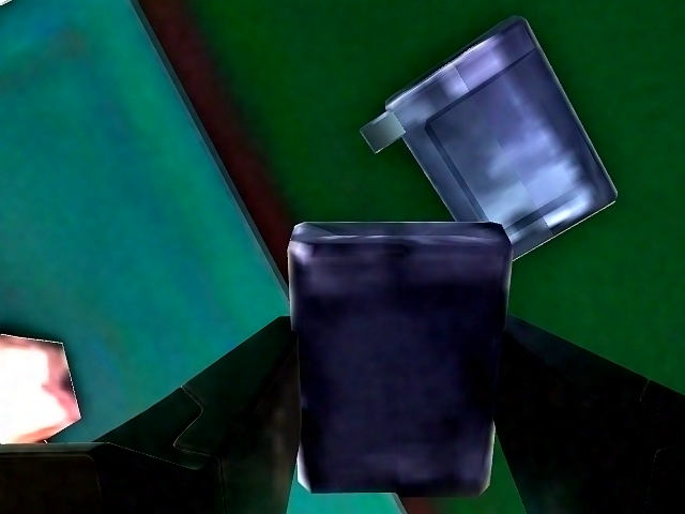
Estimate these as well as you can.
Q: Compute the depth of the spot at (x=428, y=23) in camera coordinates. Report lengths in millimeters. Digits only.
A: 141
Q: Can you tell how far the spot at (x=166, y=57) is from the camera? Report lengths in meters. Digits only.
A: 0.144
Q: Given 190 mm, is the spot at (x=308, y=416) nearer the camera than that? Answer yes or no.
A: yes
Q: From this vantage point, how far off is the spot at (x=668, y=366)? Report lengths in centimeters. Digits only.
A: 17.4
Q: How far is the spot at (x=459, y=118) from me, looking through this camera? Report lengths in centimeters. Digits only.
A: 13.6
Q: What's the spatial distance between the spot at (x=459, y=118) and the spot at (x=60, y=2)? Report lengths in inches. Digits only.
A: 3.5
